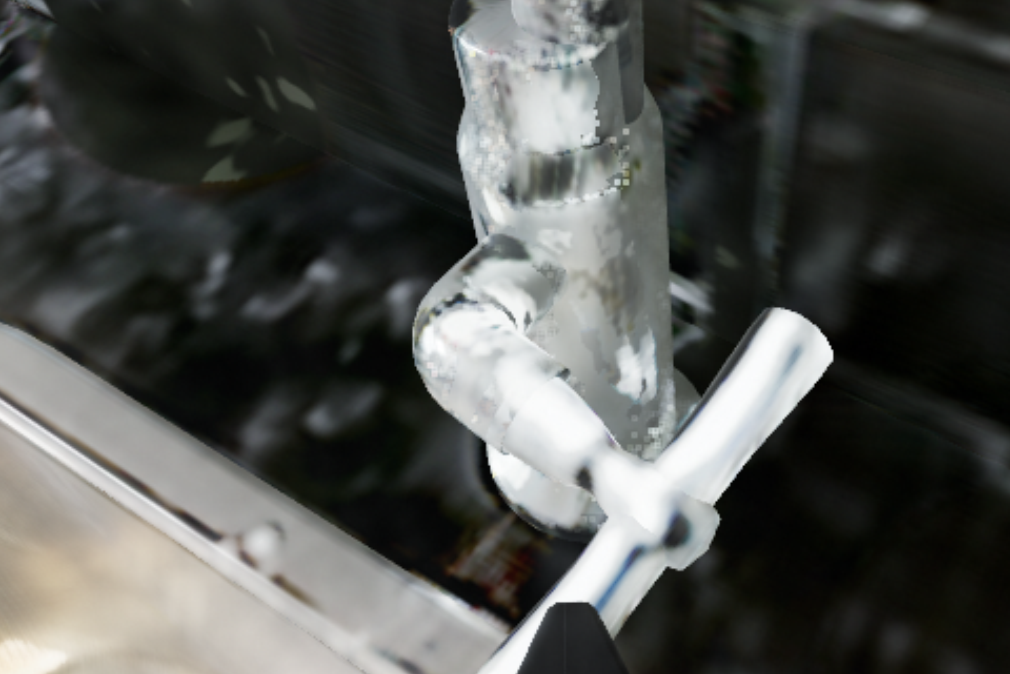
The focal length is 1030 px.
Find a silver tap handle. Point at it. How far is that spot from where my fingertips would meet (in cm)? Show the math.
Where the fingertips would meet: pixel (572, 646), depth ≈ 11.1 cm
Silver tap handle: pixel (689, 470), depth ≈ 12.0 cm
Ahead = object depth - fingertip depth = 12.0 - 11.1 = 0.9 cm
Right of the fingertips ≈ 1.4 cm
Down from the fingertips ≈ -1.8 cm
Distance = √(ahead² + right² + down²) = √(0.9² + 1.4² + (-1.8)²) = 2.5 cm
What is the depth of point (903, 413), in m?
0.20
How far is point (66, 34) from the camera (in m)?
0.30
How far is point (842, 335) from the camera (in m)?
0.19
